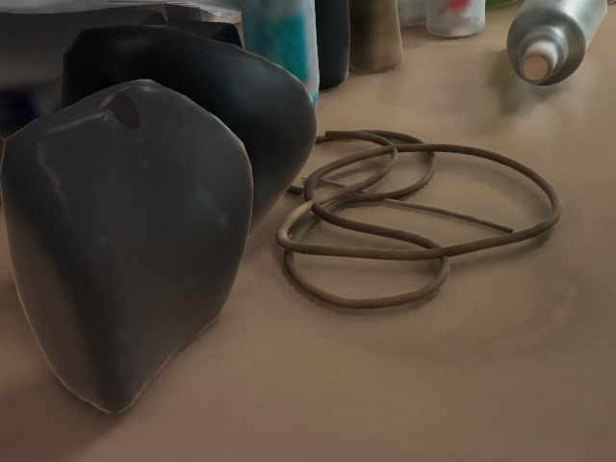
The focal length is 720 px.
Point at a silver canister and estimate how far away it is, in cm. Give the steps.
Pixel: (538, 43)
Opposite edges: (506, 42), (590, 42)
Size in the image = 590 - 506 = 84 px
Physical size ≈ 4.4 cm
Distance = focal length · physical size / size in the image = 720 · 4.4 / 84 = 37.7 cm
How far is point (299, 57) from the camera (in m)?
0.370
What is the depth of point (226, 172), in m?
0.213
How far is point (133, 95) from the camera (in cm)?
18.0
